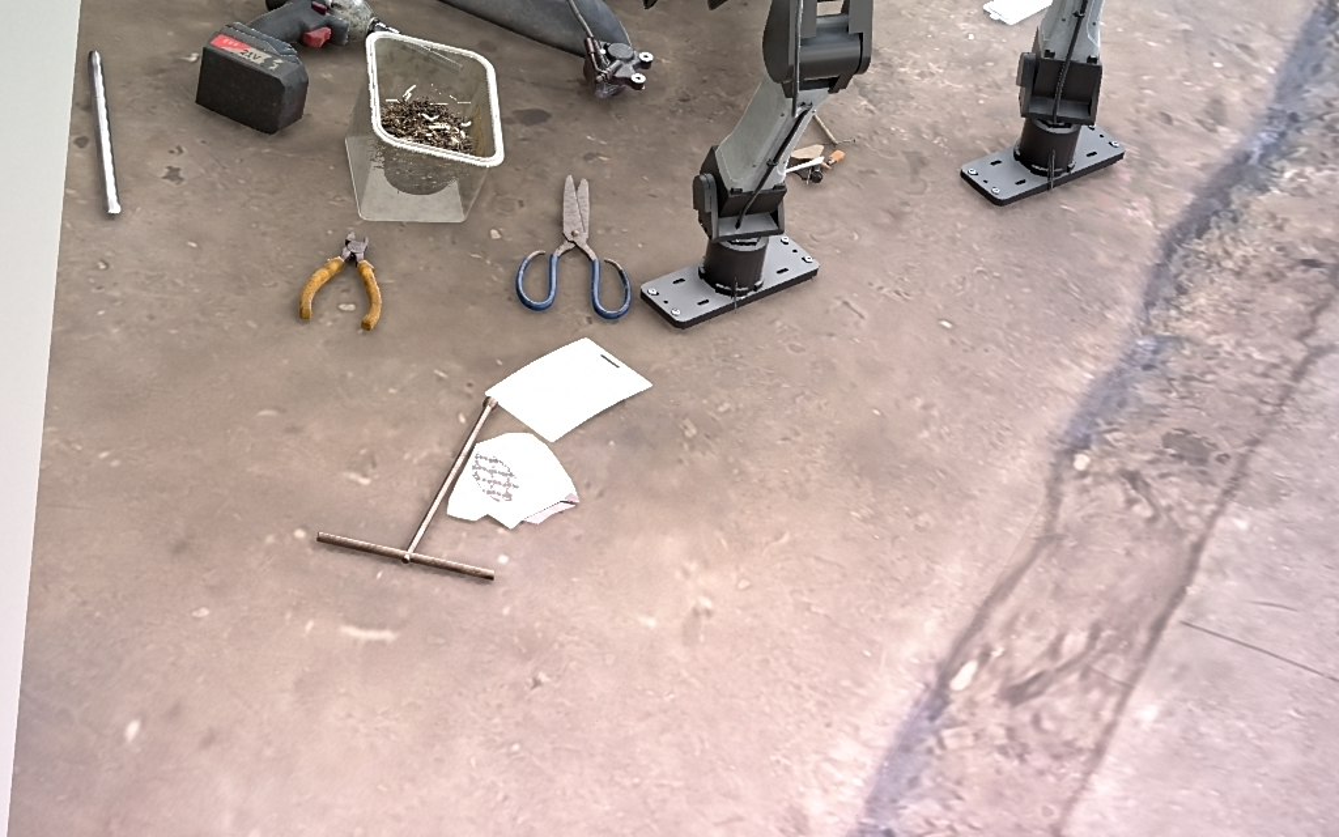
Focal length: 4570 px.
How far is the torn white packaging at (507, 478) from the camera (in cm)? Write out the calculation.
Physical span ~ 11.1 cm
Edge pixels: (464, 470), (575, 492)
Span in pixels = sqrt((575 - 464)**2 + (492 - 470)**2) = 113 px
Depth = focal length * physical span / span in pixels = 4570 * 11.1 / 113 = 448.9 cm
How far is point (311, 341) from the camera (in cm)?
462.0
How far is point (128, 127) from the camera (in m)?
4.851
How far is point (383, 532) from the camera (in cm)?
441.1
